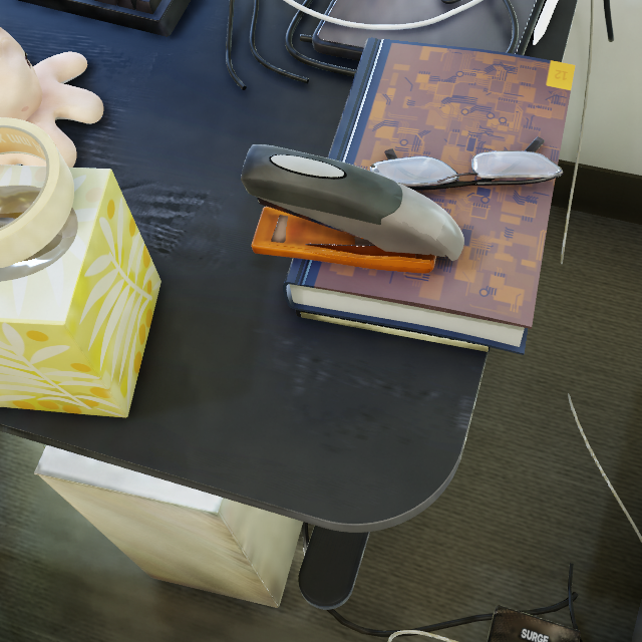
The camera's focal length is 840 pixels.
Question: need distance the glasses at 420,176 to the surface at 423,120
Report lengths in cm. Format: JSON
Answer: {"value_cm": 7.1}

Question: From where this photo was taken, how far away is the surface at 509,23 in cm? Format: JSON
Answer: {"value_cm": 72.4}

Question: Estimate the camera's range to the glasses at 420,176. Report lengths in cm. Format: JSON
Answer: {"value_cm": 57.5}

